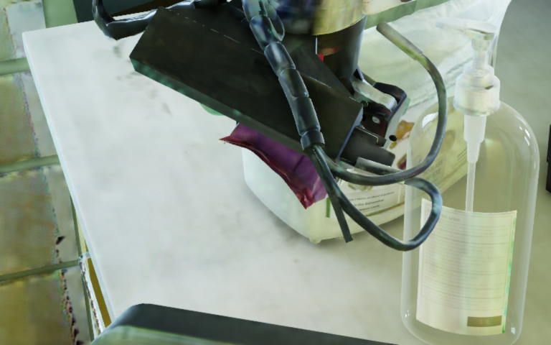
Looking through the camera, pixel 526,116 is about 1.27 meters away.
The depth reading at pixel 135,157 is 1.23 meters.
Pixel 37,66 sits 1.39 meters from the camera.
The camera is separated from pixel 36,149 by 1.94 meters.
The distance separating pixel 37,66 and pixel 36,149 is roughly 0.57 meters.
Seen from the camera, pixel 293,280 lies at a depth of 1.06 meters.
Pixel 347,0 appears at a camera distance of 0.70 meters.
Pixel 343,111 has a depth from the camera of 0.69 meters.
